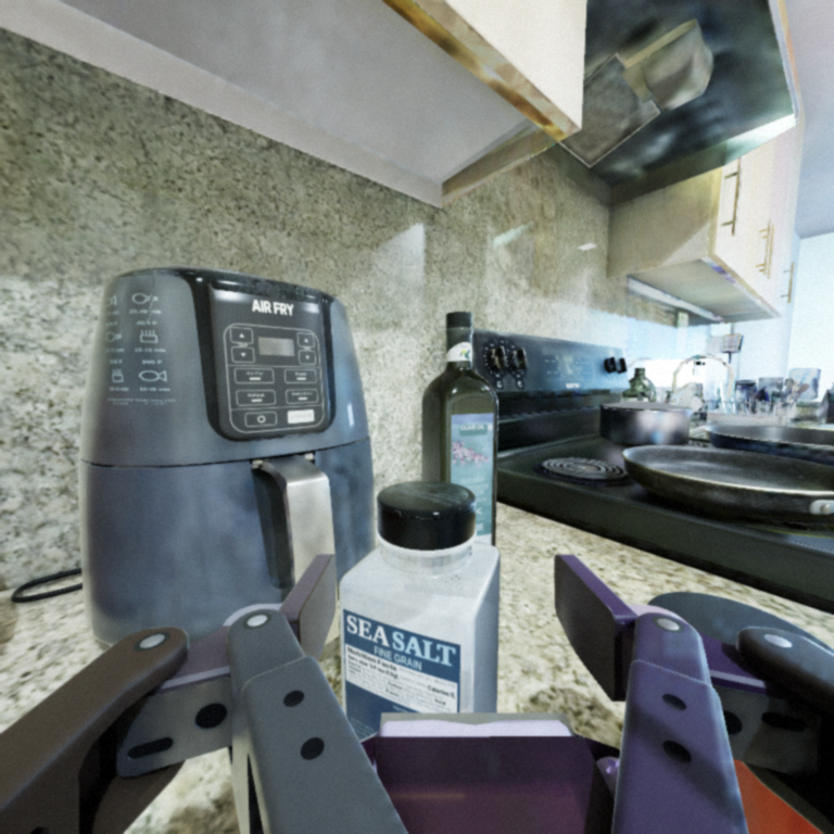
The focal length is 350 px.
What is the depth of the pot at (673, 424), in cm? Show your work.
True span ≈ 8.8 cm
Opposite edges: (644, 444), (646, 410)
Apparent span = sqrt((646 - 644)^2 + (444 - 410)^2) = 34 px
Depth = focal length * true span / apparent span = 350 * 8.8 / 34 = 90.6 cm
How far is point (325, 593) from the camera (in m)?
0.106
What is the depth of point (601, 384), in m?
1.022
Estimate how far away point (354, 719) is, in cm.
18.0
